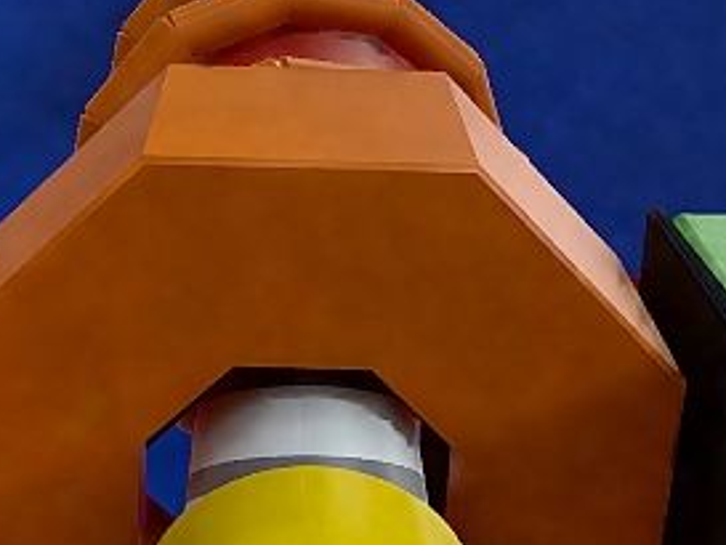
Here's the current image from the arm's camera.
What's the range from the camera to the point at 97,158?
7 cm
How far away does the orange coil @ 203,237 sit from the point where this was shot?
6 cm
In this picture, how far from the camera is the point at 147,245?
6 cm
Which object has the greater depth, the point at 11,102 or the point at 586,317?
the point at 11,102
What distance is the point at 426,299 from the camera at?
7 cm
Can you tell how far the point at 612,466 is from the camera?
7 cm
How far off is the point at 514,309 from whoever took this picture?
7 cm
